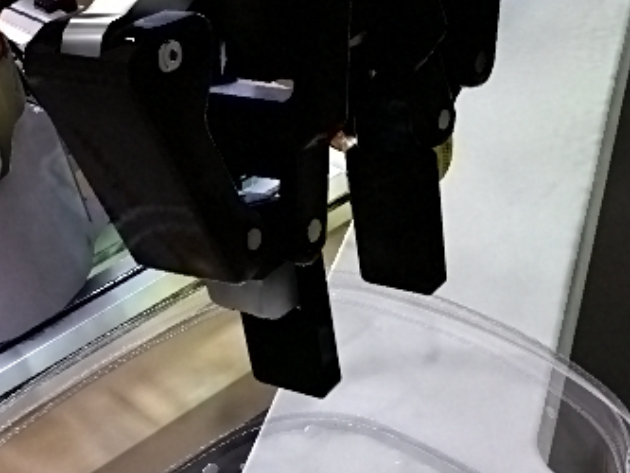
Prompt: Could you check if the spot at (589, 74) is closer to the camera than 400 mm?
Response: Nope.

Prompt: Would you say the spot at (231, 243) lies more than 600 mm from where the camera is?
Response: Nope.

Prompt: Find the distance between the spot at (78, 199) and the camera.
Response: 818 mm.

Prompt: How far does the spot at (290, 173) lie from the point of view of this shot?
Response: 281 mm.

Prompt: i need the depth for the spot at (233, 256)
Response: 268 mm.

